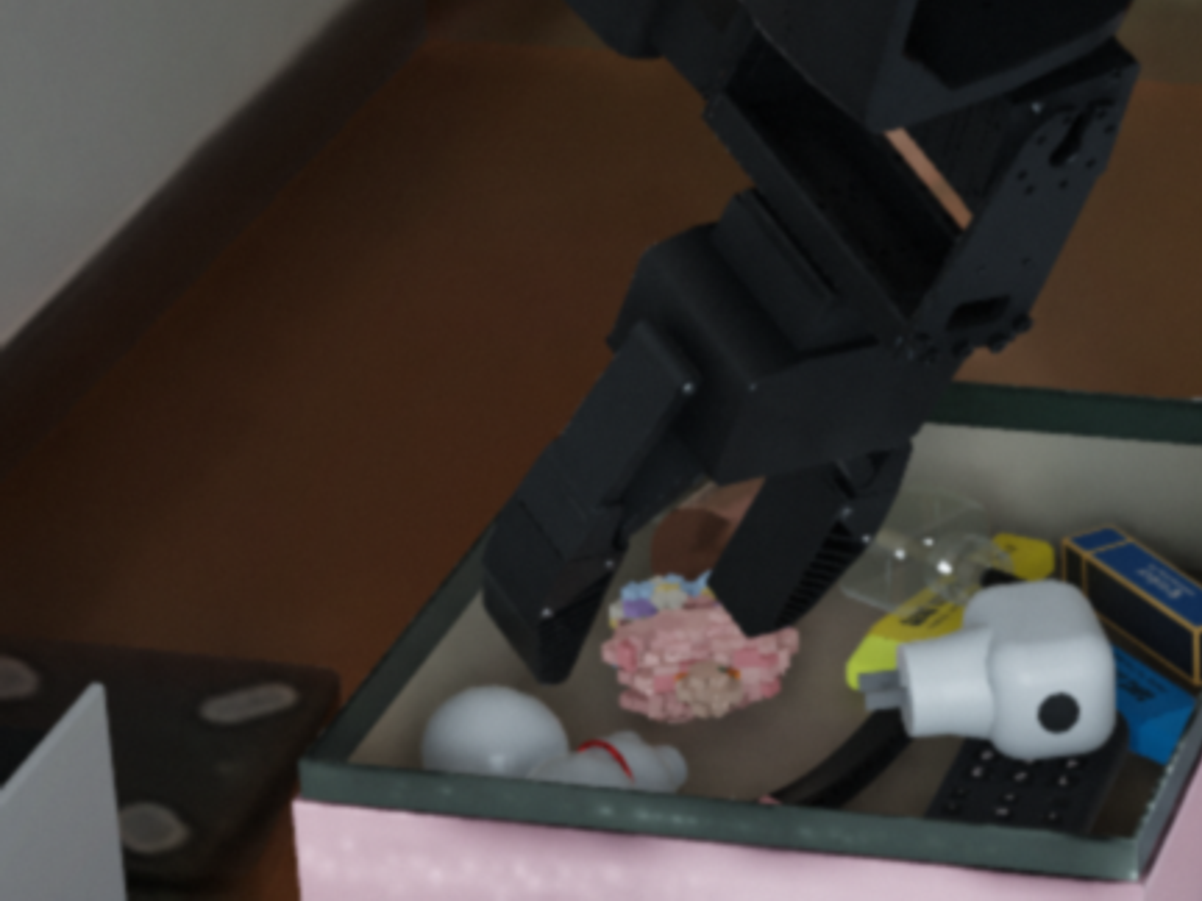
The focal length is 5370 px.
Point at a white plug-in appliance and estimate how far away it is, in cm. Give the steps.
Position in the image: (1055, 679)
Endpoints: (895, 668), (1115, 668)
Apparent size = 1115 - 895 = 220 px
Physical size: about 6.4 cm
Distance from the camera = focal length * physical size / apparent size = 5370 * 6.4 / 220 = 156.2 cm
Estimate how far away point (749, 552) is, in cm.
153.9
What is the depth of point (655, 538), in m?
1.66
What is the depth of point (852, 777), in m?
1.57
